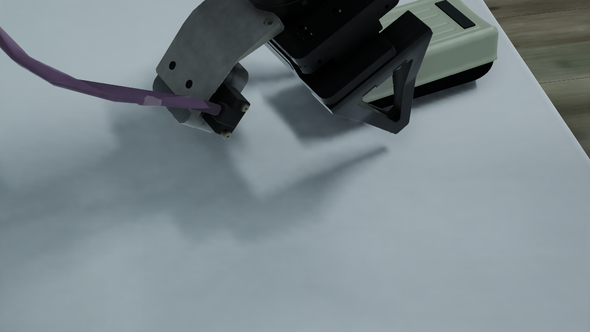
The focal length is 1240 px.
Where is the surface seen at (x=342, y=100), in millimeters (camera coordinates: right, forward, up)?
(25, 639, 34)

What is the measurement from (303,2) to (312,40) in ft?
0.071

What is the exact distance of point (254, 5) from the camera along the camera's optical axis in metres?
0.654

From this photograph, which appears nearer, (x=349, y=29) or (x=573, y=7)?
(x=349, y=29)

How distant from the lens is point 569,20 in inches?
87.65

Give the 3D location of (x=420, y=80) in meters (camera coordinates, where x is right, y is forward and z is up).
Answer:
(0.074, 0.732, 0.050)

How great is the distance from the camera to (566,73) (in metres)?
2.101

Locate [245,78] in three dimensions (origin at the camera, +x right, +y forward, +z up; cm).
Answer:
(-2.7, 67.2, 4.8)

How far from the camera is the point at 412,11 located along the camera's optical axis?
75.5cm

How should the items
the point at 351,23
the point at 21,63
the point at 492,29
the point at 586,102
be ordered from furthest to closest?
1. the point at 586,102
2. the point at 492,29
3. the point at 351,23
4. the point at 21,63

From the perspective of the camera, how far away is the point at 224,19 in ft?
2.172

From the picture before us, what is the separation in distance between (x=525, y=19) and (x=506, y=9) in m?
0.043

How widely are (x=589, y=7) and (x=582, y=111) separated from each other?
32.1 centimetres

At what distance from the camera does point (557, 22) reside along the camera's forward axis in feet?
7.280

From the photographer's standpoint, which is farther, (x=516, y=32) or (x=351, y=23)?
(x=516, y=32)

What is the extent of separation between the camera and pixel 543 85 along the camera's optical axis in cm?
207.3

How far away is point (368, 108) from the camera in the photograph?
0.672m

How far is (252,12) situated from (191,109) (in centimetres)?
6.1

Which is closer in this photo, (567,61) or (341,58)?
(341,58)

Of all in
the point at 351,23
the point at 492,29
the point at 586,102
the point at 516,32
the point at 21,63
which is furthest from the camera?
the point at 516,32

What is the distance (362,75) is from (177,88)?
10.5cm

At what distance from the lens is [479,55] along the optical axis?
74.8 cm

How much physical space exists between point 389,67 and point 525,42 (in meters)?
1.572
